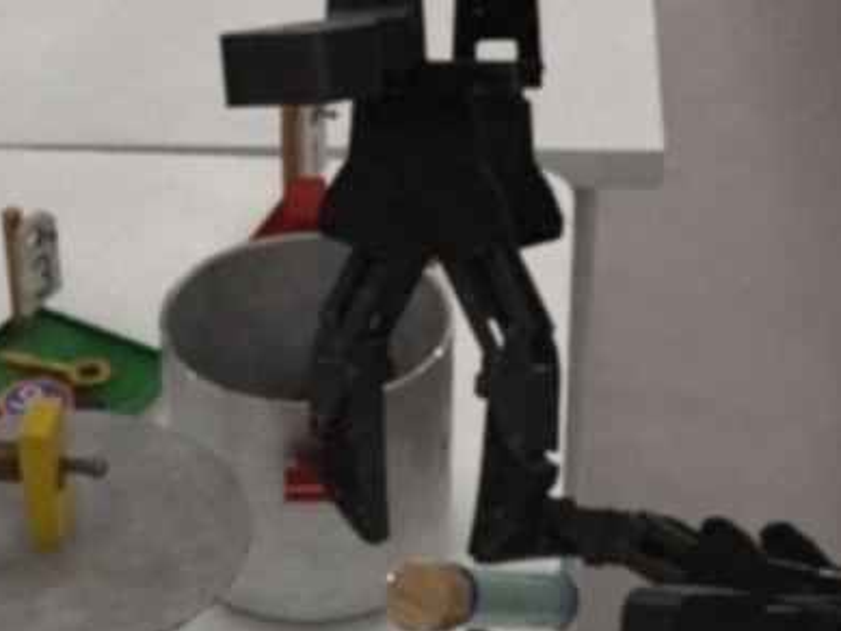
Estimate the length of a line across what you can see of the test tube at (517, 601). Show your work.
Physical span ≈ 2.7 cm
Edge pixels: (516, 630), (519, 568)
Span in the image = √((519 − 516)² + (630 − 568)²) = 62 px
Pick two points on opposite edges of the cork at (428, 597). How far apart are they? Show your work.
Physical span ≈ 3.5 cm
Edge pixels: (386, 597), (471, 597)
Span in the image = 471 − 386 = 85 px
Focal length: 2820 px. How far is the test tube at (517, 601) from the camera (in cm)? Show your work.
Distance from the camera = focal length × physical span / span in the image = 2820 × 2.7 / 62 = 122.8 cm
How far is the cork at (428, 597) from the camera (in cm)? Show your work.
Distance from the camera = focal length × physical span / span in the image = 2820 × 3.5 / 85 = 116.1 cm
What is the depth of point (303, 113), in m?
1.78
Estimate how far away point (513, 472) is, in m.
1.14
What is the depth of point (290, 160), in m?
1.82
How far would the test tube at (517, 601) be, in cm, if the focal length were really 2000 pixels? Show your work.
Distance from the camera = focal length × physical span / span in the image = 2000 × 2.7 / 62 = 87.1 cm
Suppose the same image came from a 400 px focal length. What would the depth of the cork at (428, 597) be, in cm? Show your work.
Distance from the camera = focal length × physical span / span in the image = 400 × 3.5 / 85 = 16.5 cm
